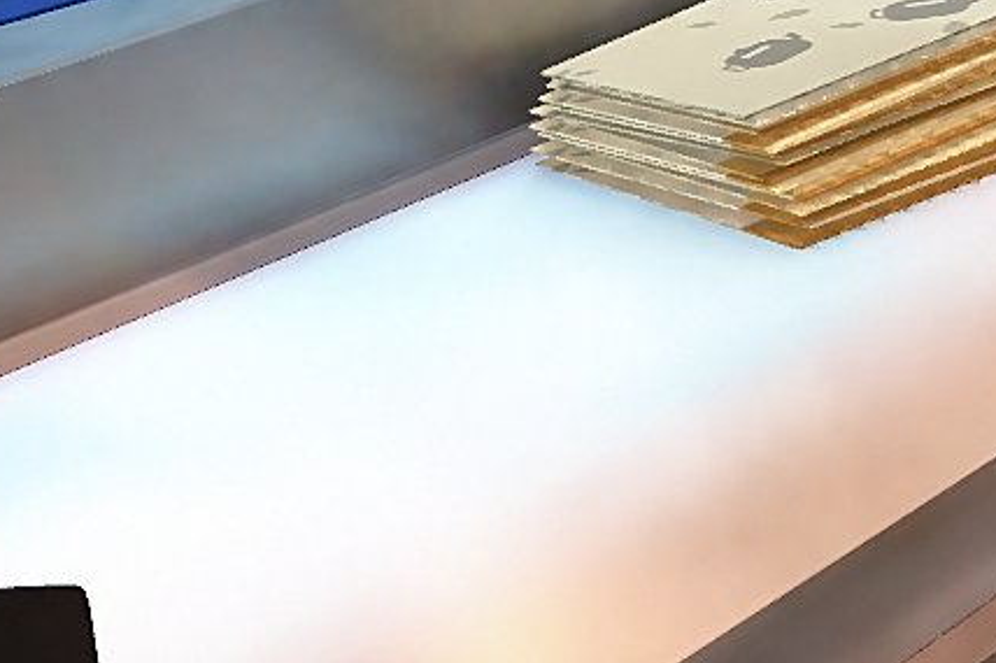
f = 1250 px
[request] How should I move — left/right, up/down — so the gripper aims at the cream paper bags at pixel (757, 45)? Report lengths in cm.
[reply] Right by 5.8 cm / up by 4.7 cm.
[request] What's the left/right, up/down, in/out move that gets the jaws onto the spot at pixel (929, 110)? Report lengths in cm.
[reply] Right by 11.2 cm / up by 2.6 cm / forward by 35.3 cm.
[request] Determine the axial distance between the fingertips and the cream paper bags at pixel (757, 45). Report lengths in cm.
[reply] Around 39.4 cm.
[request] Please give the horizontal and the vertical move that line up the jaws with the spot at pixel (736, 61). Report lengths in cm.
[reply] Right by 4.9 cm / up by 4.2 cm.
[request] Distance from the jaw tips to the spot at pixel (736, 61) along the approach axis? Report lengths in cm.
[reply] Around 38.0 cm.
